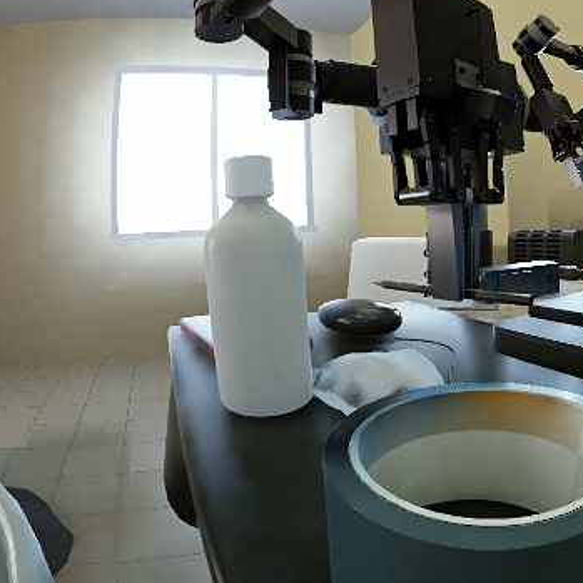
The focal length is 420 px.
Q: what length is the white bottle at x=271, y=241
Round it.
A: Best guess, 12 cm.
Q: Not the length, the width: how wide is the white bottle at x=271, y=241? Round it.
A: Roughly 6 cm.
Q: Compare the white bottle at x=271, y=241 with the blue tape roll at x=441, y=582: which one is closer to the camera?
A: The blue tape roll is in front.
